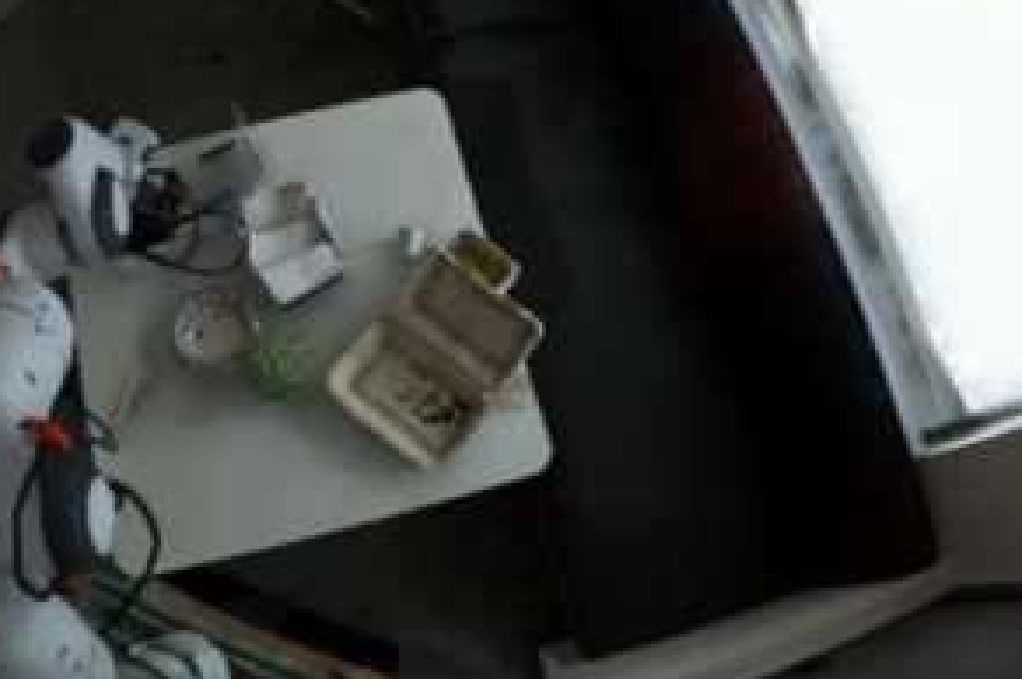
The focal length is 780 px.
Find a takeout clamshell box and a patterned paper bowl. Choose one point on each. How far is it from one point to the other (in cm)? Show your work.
Takeout clamshell box: at (474, 337), depth ≈ 126.2 cm
Patterned paper bowl: at (204, 358), depth ≈ 121.3 cm
Offset across the image ≈ 45.7 cm
Depth offset = 126.2 − 121.3 = 4.9 cm
Total distance = √(offset across the image² + depth offset²) = √(45.7² + 4.9²) = 46.0 cm
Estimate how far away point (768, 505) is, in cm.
157.3
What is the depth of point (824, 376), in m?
1.38
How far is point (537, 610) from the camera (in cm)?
186.6
